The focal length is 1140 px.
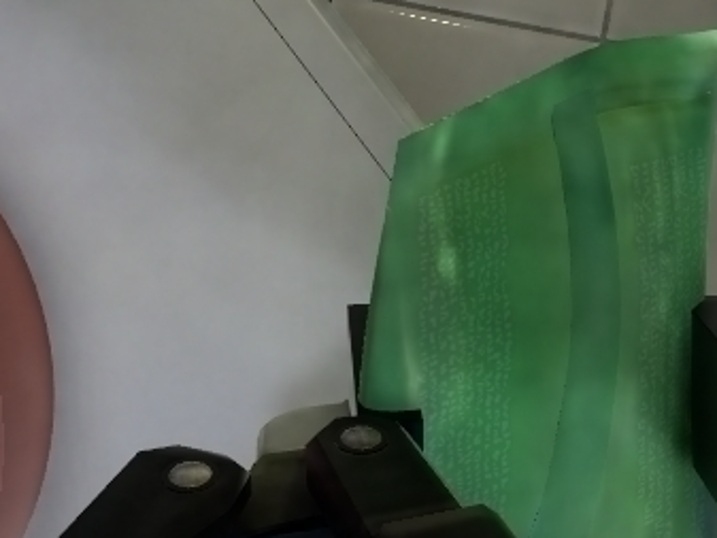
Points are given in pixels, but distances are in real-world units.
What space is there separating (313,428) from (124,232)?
0.275ft

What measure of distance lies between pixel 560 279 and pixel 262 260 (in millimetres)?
78

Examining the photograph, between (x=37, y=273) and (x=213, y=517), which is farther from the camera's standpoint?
(x=37, y=273)

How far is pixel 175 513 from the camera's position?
11.1 centimetres

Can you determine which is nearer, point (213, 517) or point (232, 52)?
point (213, 517)

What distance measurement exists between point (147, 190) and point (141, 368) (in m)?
0.033

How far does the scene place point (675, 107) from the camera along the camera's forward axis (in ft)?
0.537

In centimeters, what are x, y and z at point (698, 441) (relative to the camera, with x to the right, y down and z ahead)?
(4.7, 2.4, 16.2)

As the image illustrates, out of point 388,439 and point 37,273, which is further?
point 37,273

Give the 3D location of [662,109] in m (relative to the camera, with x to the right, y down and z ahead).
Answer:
(0.043, -0.023, 0.162)

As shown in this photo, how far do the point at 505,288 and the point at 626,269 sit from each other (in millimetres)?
21

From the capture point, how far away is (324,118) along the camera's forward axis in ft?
0.683

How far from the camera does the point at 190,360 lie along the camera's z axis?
8.23 inches

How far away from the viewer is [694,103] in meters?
0.167

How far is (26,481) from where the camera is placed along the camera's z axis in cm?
19.1

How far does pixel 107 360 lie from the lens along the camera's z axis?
0.208 metres

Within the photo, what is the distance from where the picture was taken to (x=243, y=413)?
210 mm

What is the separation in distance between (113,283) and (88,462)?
0.108 ft

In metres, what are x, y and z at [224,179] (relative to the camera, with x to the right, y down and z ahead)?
(-0.025, -0.016, 0.208)

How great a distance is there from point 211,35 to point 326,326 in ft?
0.189

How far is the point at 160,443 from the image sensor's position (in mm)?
209
